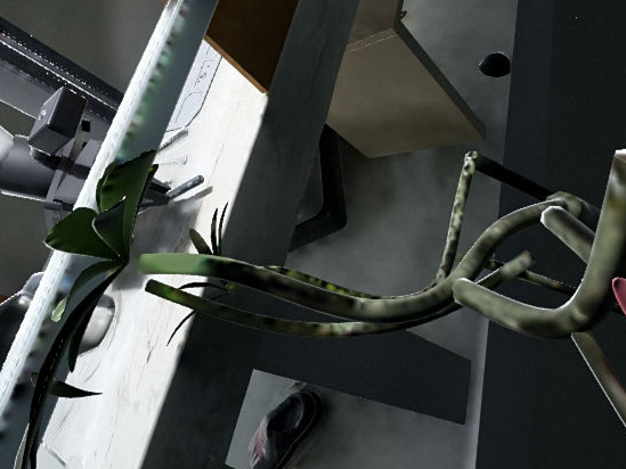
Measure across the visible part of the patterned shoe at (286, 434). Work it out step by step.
True size ≈ 8.7 cm
Edge pixels: (264, 417), (299, 445)
Apparent size = √((299 - 264)² + (445 - 417)²) = 45 px
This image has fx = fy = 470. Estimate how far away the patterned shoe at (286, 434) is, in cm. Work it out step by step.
Depth = focal length × true size / apparent size = 470 × 8.7 / 45 = 90.9 cm
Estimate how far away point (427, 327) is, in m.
0.862
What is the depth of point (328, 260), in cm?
109.5
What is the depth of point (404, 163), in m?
1.074
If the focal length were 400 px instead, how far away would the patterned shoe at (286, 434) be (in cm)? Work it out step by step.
Depth = focal length × true size / apparent size = 400 × 8.7 / 45 = 77.3 cm
